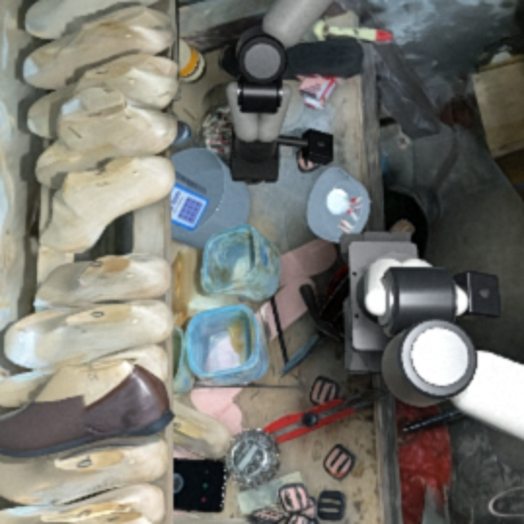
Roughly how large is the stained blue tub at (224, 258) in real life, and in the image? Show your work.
Physical size ~ 11.9 cm
Edge pixels: (202, 262), (280, 262)
Size in pixels = 280 - 202 = 78 px
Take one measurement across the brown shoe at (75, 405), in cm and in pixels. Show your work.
Physical size ~ 10.0 cm
Edge pixels: (68, 365), (83, 445)
Size in pixels = sqrt((83 - 68)**2 + (445 - 365)**2) = 81 px
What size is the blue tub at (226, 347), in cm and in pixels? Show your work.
Physical size ~ 11.8 cm
Edge pixels: (187, 354), (266, 338)
Size in pixels = sqrt((266 - 187)**2 + (354 - 338)**2) = 81 px
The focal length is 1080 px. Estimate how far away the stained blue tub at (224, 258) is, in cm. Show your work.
Depth = focal length * physical size / size in pixels = 1080 * 11.9 / 78 = 164.8 cm
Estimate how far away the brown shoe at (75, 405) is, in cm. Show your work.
Depth = focal length * physical size / size in pixels = 1080 * 10.0 / 81 = 133.3 cm
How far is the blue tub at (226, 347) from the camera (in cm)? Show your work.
Depth = focal length * physical size / size in pixels = 1080 * 11.8 / 81 = 157.3 cm
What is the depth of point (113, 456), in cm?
127.5
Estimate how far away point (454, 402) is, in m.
0.851
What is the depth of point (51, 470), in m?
1.315
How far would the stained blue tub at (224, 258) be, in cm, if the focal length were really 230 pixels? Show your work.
Depth = focal length * physical size / size in pixels = 230 * 11.9 / 78 = 35.1 cm
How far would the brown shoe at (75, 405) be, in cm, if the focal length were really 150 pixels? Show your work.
Depth = focal length * physical size / size in pixels = 150 * 10.0 / 81 = 18.5 cm
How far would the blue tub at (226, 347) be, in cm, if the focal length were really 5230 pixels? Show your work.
Depth = focal length * physical size / size in pixels = 5230 * 11.8 / 81 = 761.9 cm
